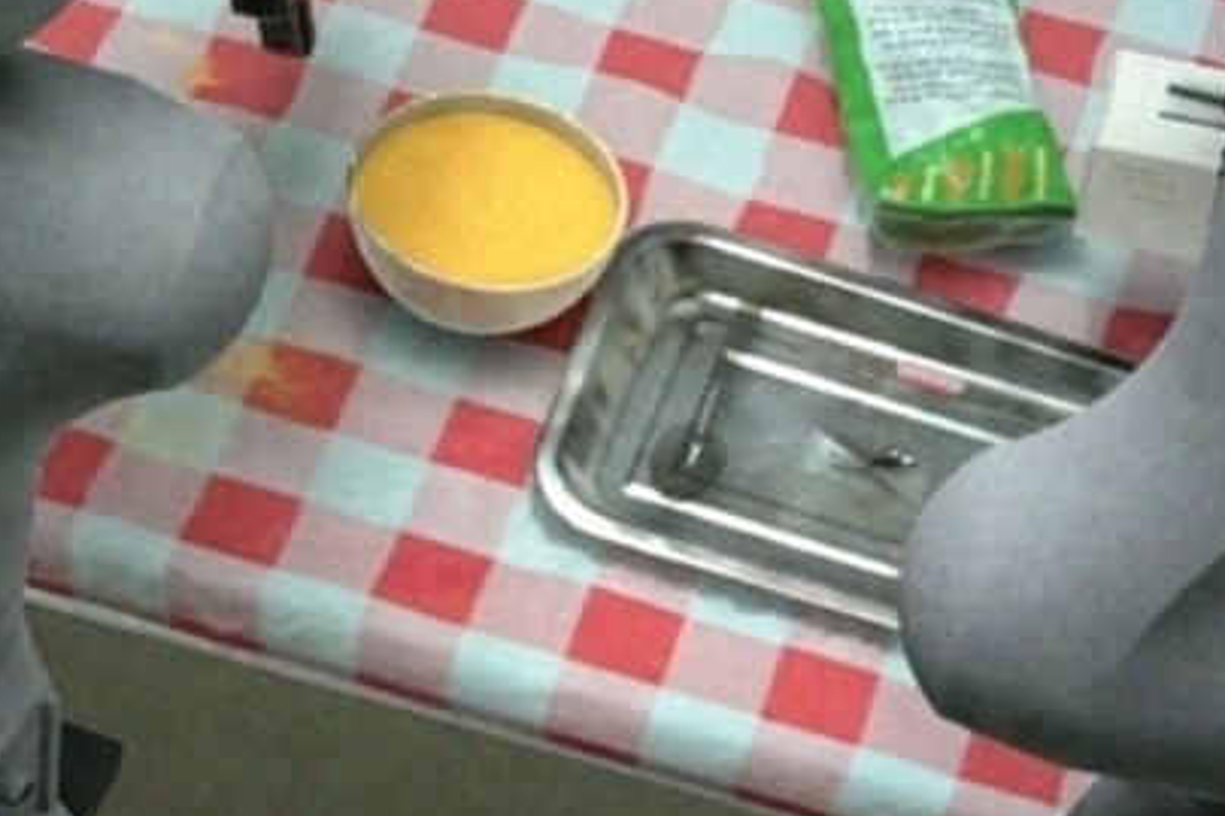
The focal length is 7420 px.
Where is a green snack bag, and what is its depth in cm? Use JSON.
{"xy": [896, 43], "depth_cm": 315.4}
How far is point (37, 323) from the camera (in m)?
2.558
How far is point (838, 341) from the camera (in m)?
3.072
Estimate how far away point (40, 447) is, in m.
2.642
